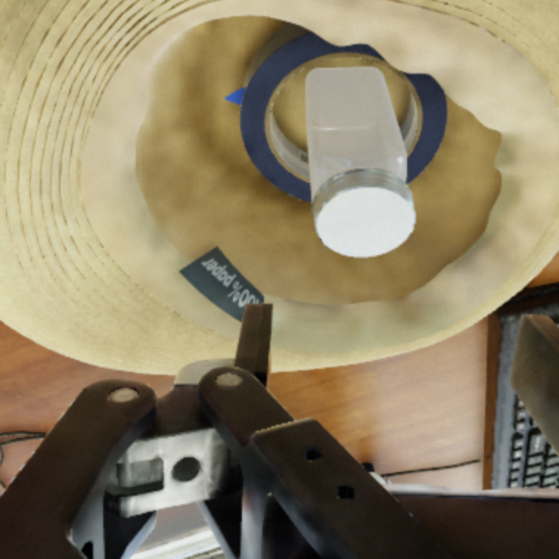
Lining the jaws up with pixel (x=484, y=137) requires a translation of 0.081 metres right and 0.031 metres up.
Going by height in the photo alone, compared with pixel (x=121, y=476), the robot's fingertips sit higher.
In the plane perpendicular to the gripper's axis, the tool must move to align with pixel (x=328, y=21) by 0.013 metres left and 0.087 metres up.
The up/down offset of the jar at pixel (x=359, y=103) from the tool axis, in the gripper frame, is 0.052 metres up.
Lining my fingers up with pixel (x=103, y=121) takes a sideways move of 0.096 metres left.
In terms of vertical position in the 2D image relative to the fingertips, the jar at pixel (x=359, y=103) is further up.
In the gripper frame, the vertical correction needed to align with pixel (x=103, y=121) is 0.051 metres up.
